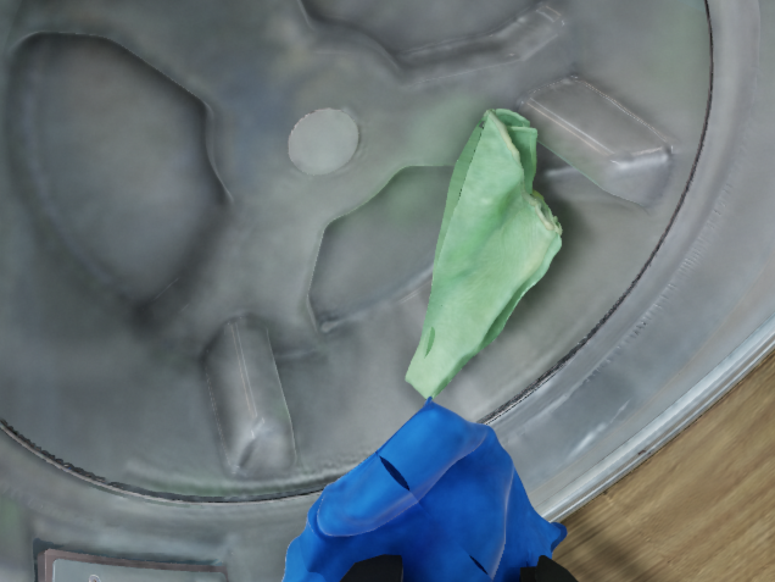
To grasp the green cloth at (512, 256), the jaws have to slide right.
To line the gripper up with the green cloth at (512, 256) in its own frame, it must move eight centimetres up.
Along the gripper's pointing direction, the green cloth at (512, 256) lies ahead of the fingertips by eight centimetres.
